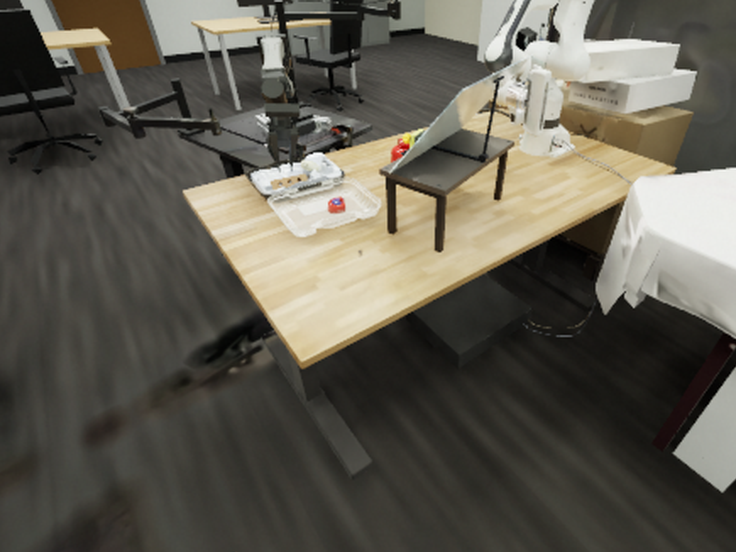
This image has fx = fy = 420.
Input: Which of the whiteboard at (501, 77) and the white moulded tray at (261, 183) is the camera farther from?
a: the whiteboard b: the white moulded tray
Output: b: the white moulded tray
Input: Which one is closer to the lens, the white box at (635, 58) or the small dark table at (418, 176), in this image?
a: the white box b: the small dark table
Output: b: the small dark table
Input: Can you tell how far the plastic case at (303, 204) is from the camera?
a: 0.69 m b: 1.35 m
Output: b: 1.35 m
Input: Need depth of point (229, 273) from the camera.
a: 2.31 m b: 8.21 m c: 4.36 m d: 15.46 m
Output: a: 2.31 m
Input: Estimate depth: point (525, 383).
a: 1.61 m b: 0.93 m
Output: a: 1.61 m
Input: Estimate the true distance between the small dark table at (418, 176) and point (229, 273).
a: 9.42 m b: 5.15 m c: 2.82 m d: 1.55 m
Output: d: 1.55 m
Input: how much further is point (83, 331) than point (450, 212) from the cam
a: 0.47 m b: 0.78 m
Output: b: 0.78 m
